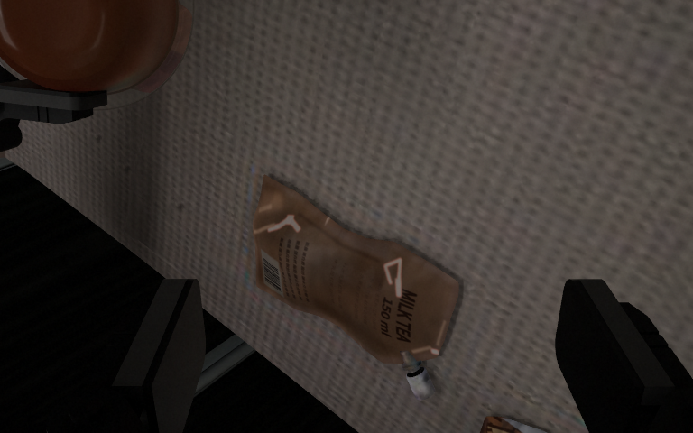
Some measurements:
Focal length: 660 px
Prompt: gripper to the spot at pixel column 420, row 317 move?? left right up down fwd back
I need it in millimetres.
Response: Right 46 millimetres, down 190 millimetres, forward 269 millimetres.

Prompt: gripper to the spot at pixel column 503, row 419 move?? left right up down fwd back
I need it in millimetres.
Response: Right 105 millimetres, down 254 millimetres, forward 236 millimetres.

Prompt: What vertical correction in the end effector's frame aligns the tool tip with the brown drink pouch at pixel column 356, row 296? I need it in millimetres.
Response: Down 187 millimetres.

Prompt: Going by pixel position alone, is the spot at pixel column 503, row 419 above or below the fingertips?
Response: Below.

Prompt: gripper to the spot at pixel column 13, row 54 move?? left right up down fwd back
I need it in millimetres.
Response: Left 127 millimetres, up 32 millimetres, forward 112 millimetres.

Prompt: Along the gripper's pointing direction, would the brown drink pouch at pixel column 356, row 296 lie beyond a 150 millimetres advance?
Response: Yes.

